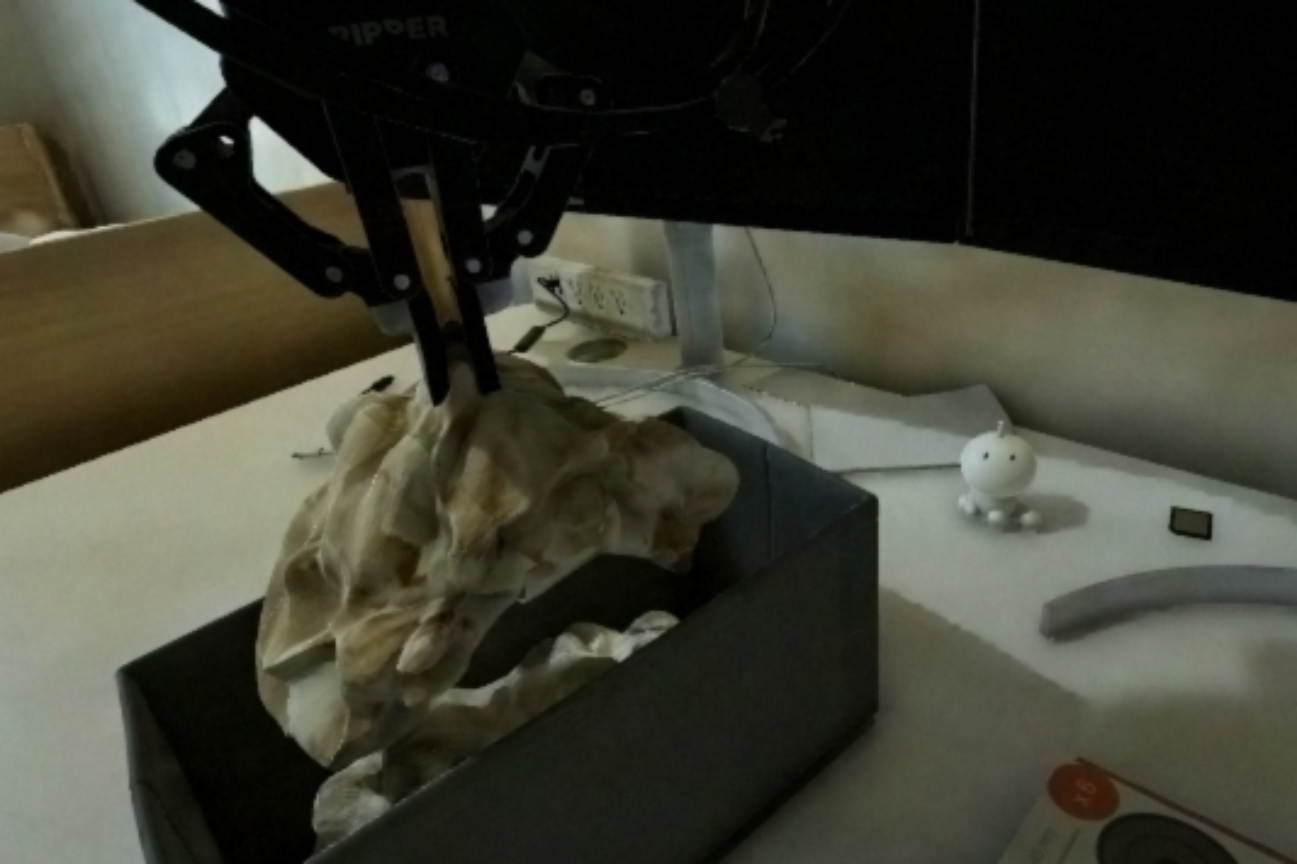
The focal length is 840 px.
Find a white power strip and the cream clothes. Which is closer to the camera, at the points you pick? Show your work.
White power strip: pixel (607, 300), depth: about 93.5 cm
Cream clothes: pixel (390, 585), depth: about 26.8 cm
Depths: 26.8 < 93.5
Answer: cream clothes
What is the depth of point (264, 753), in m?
0.36
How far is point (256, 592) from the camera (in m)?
0.58
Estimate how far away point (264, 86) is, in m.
0.23
